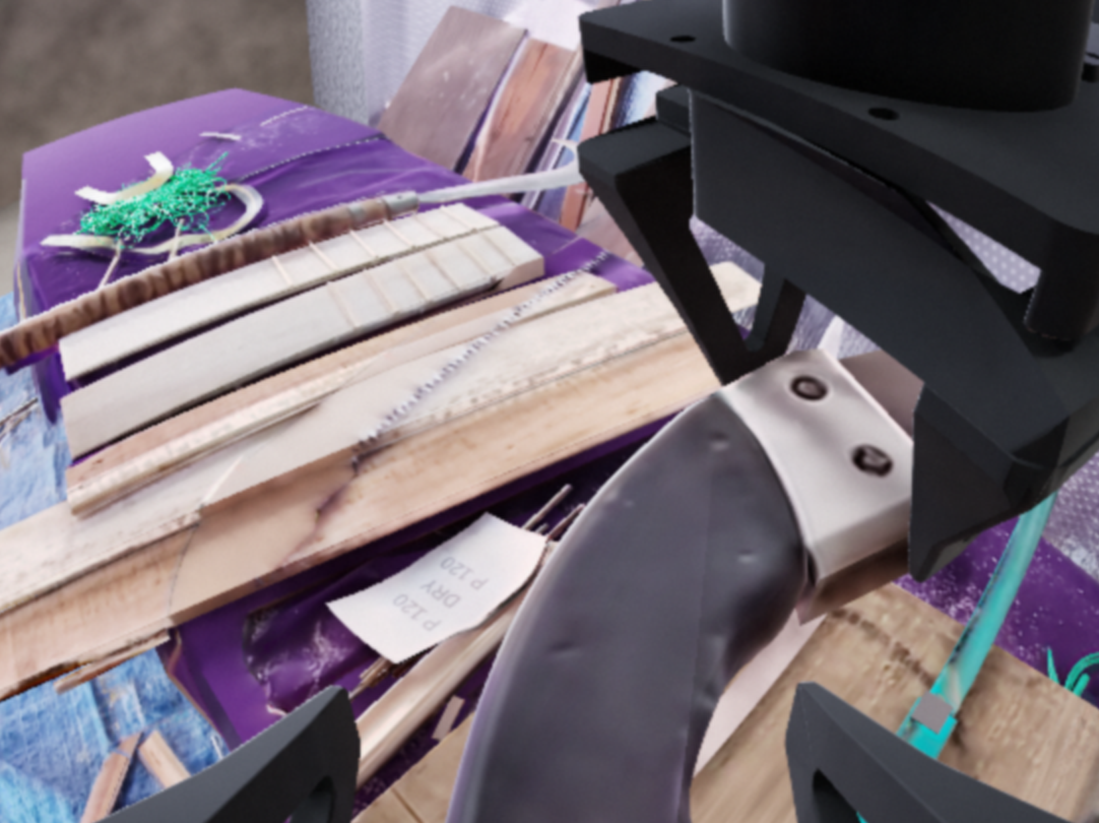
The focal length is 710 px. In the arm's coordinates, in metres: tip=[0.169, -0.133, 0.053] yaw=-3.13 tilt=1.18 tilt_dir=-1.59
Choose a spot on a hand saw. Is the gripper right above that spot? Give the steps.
Hand saw: at (629, 629)
Going straight down, the gripper lands at: (567, 747)
Gap right in the picture ≈ 0.010 m
Gap up in the picture ≈ 0.016 m
Picture right, in the arm's axes = (cos(yaw), sin(yaw)) = (cos(-3.13), sin(-3.13)) = (-1.000, -0.012)
Picture up, in the arm's axes = (-sin(yaw), cos(yaw)) = (0.012, -1.000)
Move = gap right × picture right + gap up × picture up = 0.010 × (-1.000, -0.012) + 0.016 × (0.012, -1.000) = (-0.010, -0.016) m
Target = tip + move = (0.169, -0.133) + (-0.010, -0.016) = (0.159, -0.149) m
Distance to move = √((-0.010)² + (-0.016)²) = 0.019 m
Lined up (within 0.02 m)? 0.019 < 0.02, so yes
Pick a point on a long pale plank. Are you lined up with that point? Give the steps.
Long pale plank: at (387, 410)
Going straight down, the gripper lands at: (567, 747)
Gap right in the picture ≈ -0.100 m
Gap up in the picture ≈ 0.275 m
Picture right, in the arm's axes = (cos(yaw), sin(yaw)) = (cos(-3.13), sin(-3.13)) = (-1.000, -0.012)
Picture up, in the arm's axes = (-sin(yaw), cos(yaw)) = (0.012, -1.000)
Move = gap right × picture right + gap up × picture up = -0.100 × (-1.000, -0.012) + 0.275 × (0.012, -1.000) = (0.103, -0.274) m
Target = tip + move = (0.169, -0.133) + (0.103, -0.274) = (0.272, -0.407) m
Distance to move = √(0.103² + (-0.274)²) = 0.293 m
Lined up (within 0.02 m)? 0.293 ≥ 0.02, so no
